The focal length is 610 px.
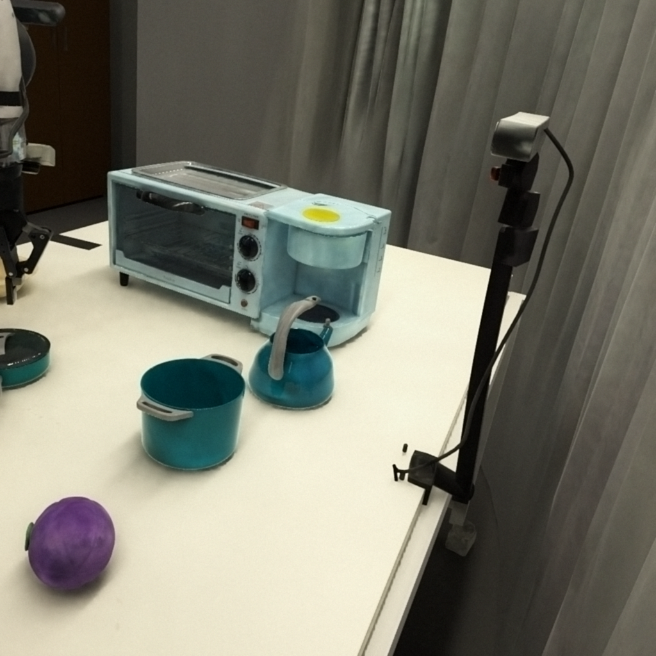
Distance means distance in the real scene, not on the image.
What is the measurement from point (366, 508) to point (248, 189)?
2.051 ft

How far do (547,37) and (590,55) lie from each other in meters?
0.217

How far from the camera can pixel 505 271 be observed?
1.978 feet

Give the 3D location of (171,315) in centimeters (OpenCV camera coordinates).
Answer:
(-26.2, -2.1, 102.6)

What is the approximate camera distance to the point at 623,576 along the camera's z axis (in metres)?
0.513

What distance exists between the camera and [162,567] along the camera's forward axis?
0.545 metres

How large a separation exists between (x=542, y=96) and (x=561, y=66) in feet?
0.304

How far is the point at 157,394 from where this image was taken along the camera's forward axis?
28.34 inches

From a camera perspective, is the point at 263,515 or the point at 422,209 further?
the point at 422,209

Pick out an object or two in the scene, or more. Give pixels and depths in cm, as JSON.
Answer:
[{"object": "blue kettle", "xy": [294, 379], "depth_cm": 79.5}, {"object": "metal tray", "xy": [205, 179], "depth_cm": 109.3}, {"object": "purple toy vegetable", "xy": [55, 547], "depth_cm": 48.0}, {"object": "small frying pan", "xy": [15, 377], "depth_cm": 76.0}, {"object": "blue cooking pot", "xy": [206, 420], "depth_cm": 64.1}]

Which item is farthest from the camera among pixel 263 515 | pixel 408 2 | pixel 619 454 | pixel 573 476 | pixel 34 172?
pixel 408 2

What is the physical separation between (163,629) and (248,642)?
0.068m

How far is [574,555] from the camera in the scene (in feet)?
2.580

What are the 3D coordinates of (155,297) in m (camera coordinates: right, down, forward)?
(-0.305, -0.054, 1.084)

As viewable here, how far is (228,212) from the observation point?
0.944 metres

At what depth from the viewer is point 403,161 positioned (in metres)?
2.399

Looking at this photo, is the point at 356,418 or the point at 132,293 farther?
the point at 132,293

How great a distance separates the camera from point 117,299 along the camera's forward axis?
1055mm
